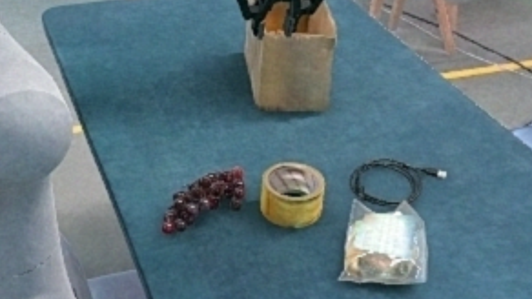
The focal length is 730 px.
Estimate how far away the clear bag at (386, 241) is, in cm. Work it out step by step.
Real size ≈ 10.9 cm
Edges: (346, 239), (426, 244)
Size in the image = sqrt((426 - 346)^2 + (244 - 239)^2) = 80 px
Distance = focal length * real size / size in the image = 730 * 10.9 / 80 = 99.5 cm
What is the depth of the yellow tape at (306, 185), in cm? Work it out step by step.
Real size ≈ 8.9 cm
Edges: (262, 195), (324, 195)
Size in the image = 324 - 262 = 62 px
Distance = focal length * real size / size in the image = 730 * 8.9 / 62 = 104.8 cm
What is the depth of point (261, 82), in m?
1.278
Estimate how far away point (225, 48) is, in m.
1.511
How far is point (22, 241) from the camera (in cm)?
71.6
